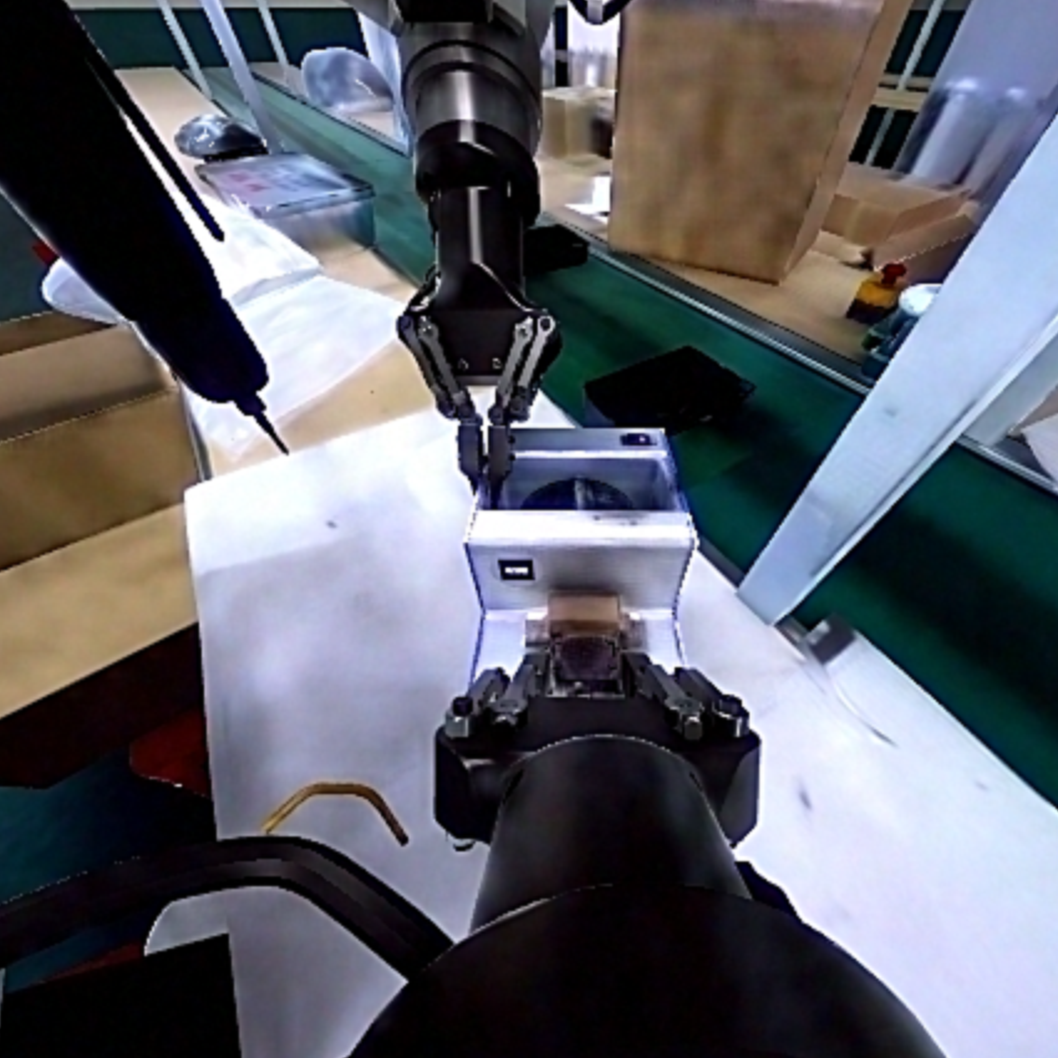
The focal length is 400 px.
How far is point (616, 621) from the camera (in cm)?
22.2
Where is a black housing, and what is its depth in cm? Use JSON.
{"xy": [608, 407], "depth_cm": 54.0}
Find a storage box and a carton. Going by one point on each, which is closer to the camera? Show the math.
Storage box: pixel (352, 235), depth ~ 82.1 cm
Carton: pixel (725, 63), depth ~ 60.4 cm
Depths: 60.4 < 82.1
Closer to the camera: carton
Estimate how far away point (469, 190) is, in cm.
20.4
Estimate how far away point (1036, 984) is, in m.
0.222
